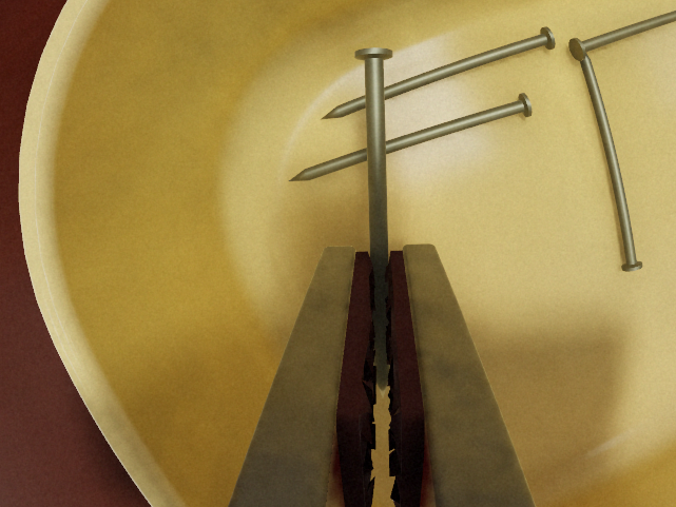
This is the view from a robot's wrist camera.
Farther one, the spot at [163, 193] or the spot at [665, 304]? Answer in a sentence.
The spot at [665, 304] is farther.
From where this photo was taken, how far away is the grey nail at [596, 99]? Answer in a sentence.
The camera is 0.090 metres from the grey nail at [596, 99].
Let me know the depth of the spot at [596, 397]. Tell me briefly.
Roughly 0.107 metres.
Check: the spot at [268, 167] nearer than 0.13 metres to camera? True or false?
True.
Depth estimate for the spot at [245, 450], please. Tell me briefly.
Looks like 0.077 metres.
Please report the distance between the lens and the spot at [381, 246]. Tell me briefly.
Around 0.069 metres.
Under 0.03 metres from the camera, the spot at [281, 11]? True or false?
False.
